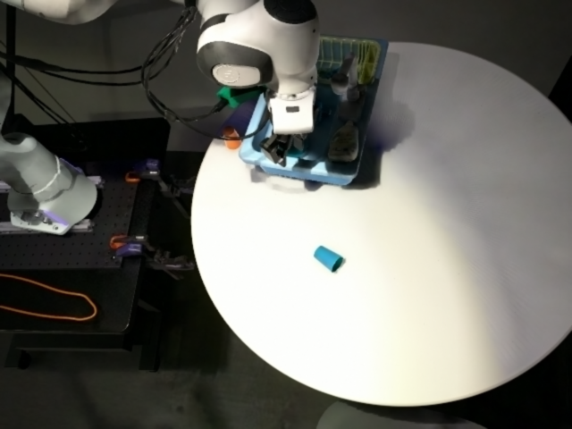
range to the grey toy faucet at column 339, row 87: 0.80 metres
point-to-point distance the yellow green basket at column 367, row 74–the blue cup at column 328, row 261: 0.48 metres
nearer to lens (the blue cup at column 328, row 261 / the yellow green basket at column 367, row 74): The blue cup
